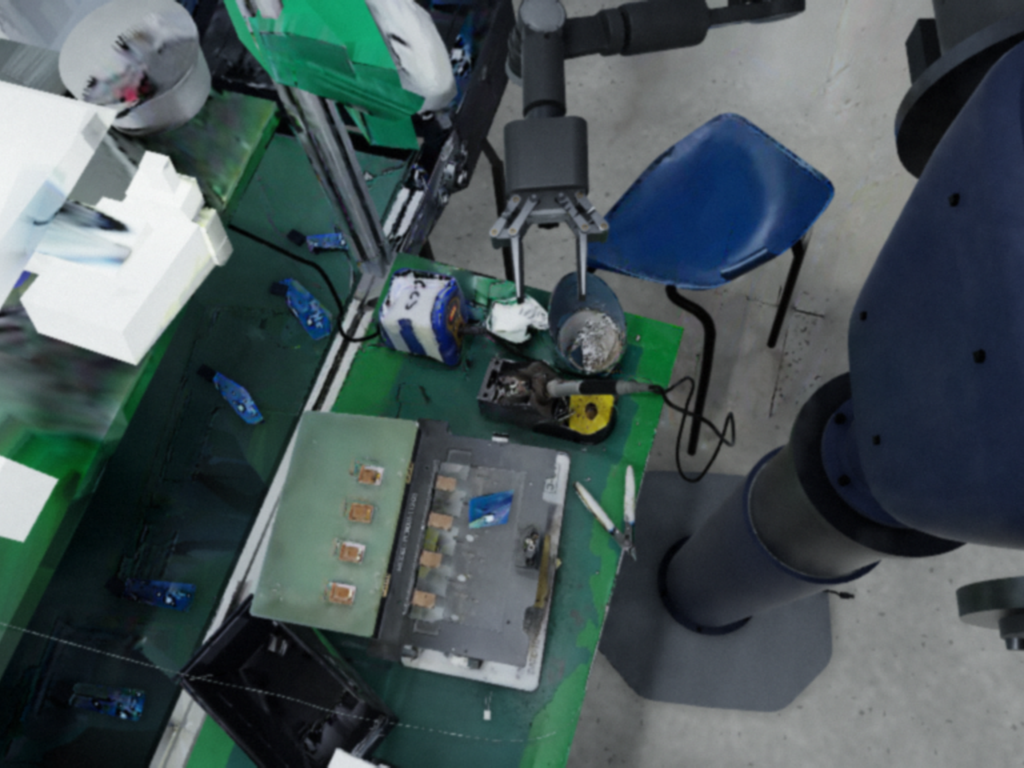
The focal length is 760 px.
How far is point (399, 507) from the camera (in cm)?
87.1
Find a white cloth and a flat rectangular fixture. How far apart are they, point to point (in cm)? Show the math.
White cloth: at (507, 315), depth ~ 105.7 cm
Flat rectangular fixture: at (478, 588), depth ~ 85.1 cm
Gap across the image ~ 32.9 cm
Depth gap = 105.7 - 85.1 = 20.6 cm
Straight-line distance = sqrt(gap across the image**2 + depth gap**2) = sqrt(32.9**2 + 20.6**2) = 38.8 cm
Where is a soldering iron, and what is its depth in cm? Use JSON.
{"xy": [558, 390], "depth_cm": 93.5}
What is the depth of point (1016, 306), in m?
0.37
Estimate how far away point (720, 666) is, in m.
1.57
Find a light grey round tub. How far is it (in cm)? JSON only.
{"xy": [146, 44], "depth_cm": 76.6}
